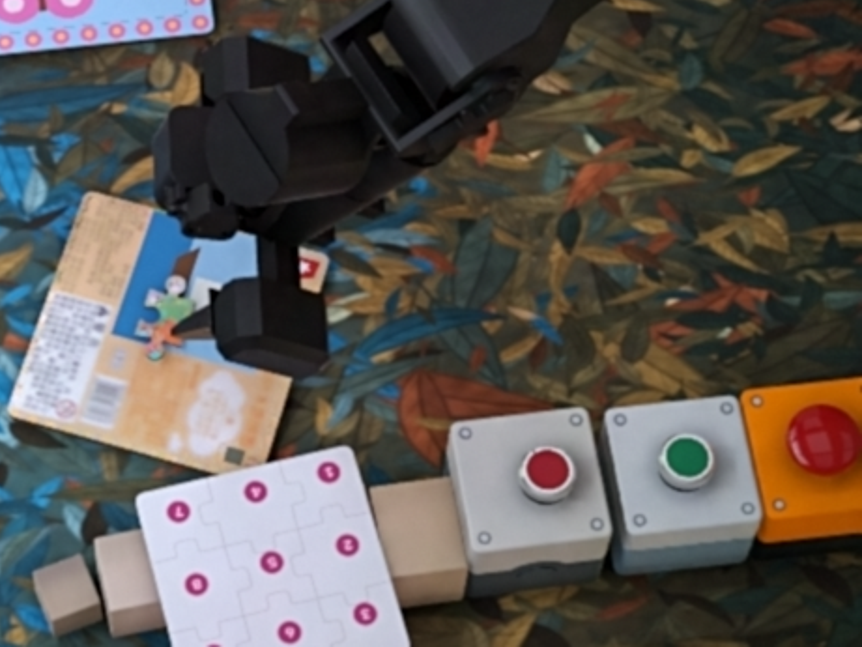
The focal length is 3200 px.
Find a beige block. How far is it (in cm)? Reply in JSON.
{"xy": [406, 530], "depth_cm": 169.3}
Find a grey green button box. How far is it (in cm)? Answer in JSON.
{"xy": [649, 488], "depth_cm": 168.9}
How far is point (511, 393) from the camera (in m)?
1.78
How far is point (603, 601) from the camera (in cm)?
172.4
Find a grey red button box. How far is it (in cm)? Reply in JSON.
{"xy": [496, 474], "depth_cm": 168.7}
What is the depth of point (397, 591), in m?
1.70
